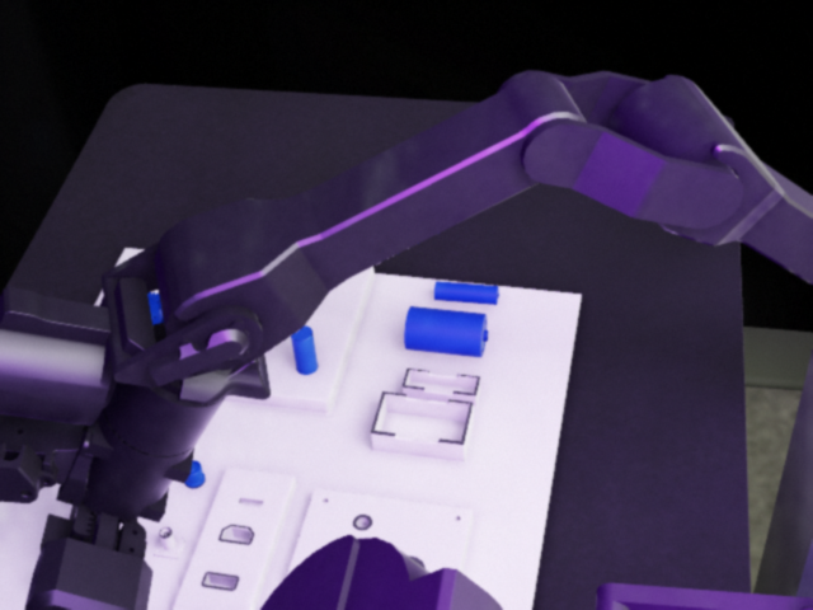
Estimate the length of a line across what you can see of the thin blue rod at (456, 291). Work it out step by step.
Actual size: about 5.0 cm
Edges: (434, 290), (498, 295)
Size in the image = sqrt((498 - 434)^2 + (295 - 290)^2) = 64 px
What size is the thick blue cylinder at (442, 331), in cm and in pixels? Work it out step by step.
Actual size: about 6.1 cm
Edges: (405, 327), (487, 336)
Size in the image = sqrt((487 - 405)^2 + (336 - 327)^2) = 82 px
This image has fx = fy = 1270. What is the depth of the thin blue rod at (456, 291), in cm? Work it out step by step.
Distance = focal length * actual size / size in the image = 1270 * 5.0 / 64 = 99.2 cm
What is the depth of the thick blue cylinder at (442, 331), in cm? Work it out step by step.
Distance = focal length * actual size / size in the image = 1270 * 6.1 / 82 = 94.5 cm
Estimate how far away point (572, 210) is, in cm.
108.4
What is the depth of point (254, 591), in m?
0.811
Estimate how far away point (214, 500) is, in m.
0.866
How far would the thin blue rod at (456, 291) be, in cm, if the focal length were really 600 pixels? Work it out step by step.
Distance = focal length * actual size / size in the image = 600 * 5.0 / 64 = 46.9 cm
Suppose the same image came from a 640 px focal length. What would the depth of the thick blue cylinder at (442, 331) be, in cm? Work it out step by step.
Distance = focal length * actual size / size in the image = 640 * 6.1 / 82 = 47.6 cm
